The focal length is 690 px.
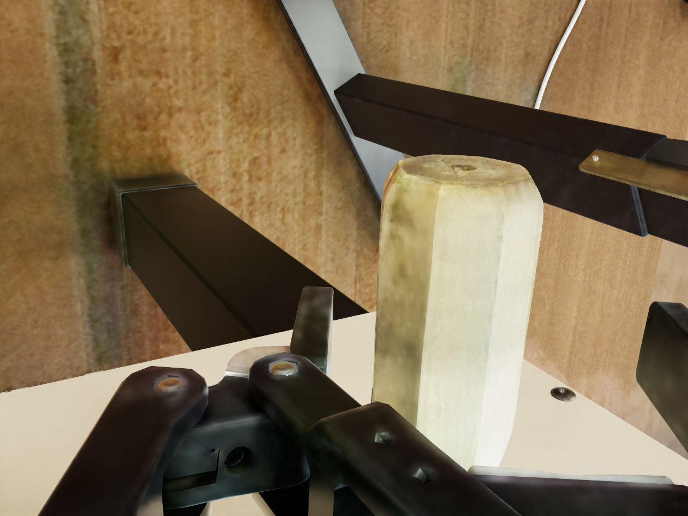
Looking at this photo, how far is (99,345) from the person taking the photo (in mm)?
986

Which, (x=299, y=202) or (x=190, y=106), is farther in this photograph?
(x=299, y=202)

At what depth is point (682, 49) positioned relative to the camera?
1407 mm

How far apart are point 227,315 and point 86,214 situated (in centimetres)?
44.6

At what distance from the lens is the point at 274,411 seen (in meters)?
0.110

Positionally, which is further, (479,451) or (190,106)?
(190,106)

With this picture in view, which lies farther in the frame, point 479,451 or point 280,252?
point 280,252

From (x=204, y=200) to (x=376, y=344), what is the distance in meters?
0.715

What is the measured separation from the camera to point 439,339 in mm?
148

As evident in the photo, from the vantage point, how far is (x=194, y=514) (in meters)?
0.117

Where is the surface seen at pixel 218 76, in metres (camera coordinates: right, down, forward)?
(-0.173, -0.251, 0.945)

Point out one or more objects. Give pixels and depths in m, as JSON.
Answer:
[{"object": "foosball rod", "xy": [427, 301], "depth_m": 0.145}, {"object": "white cable", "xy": [549, 71], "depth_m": 1.234}]

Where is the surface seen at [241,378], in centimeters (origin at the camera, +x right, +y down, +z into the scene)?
(-1.9, 2.2, 12.6)

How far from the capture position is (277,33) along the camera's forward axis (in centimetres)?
96.7

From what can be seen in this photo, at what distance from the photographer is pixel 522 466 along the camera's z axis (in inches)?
12.97

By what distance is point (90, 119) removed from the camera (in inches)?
34.67

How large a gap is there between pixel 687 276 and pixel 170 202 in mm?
1362

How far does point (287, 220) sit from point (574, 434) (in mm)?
762
